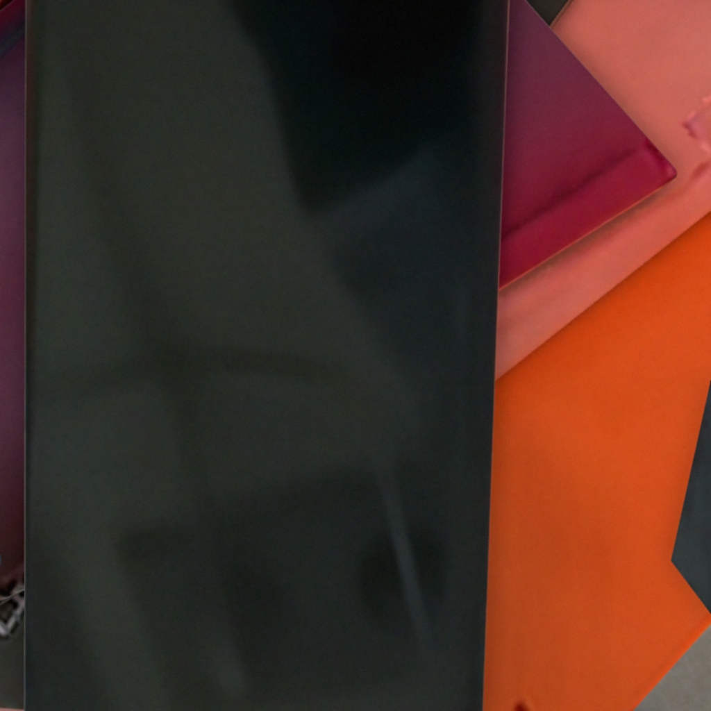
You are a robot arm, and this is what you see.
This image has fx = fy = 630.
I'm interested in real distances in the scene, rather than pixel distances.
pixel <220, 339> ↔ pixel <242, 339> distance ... 4 mm
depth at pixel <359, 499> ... 95 mm
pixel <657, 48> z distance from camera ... 106 mm
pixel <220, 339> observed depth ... 100 mm
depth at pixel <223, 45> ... 101 mm
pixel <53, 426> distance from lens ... 104 mm
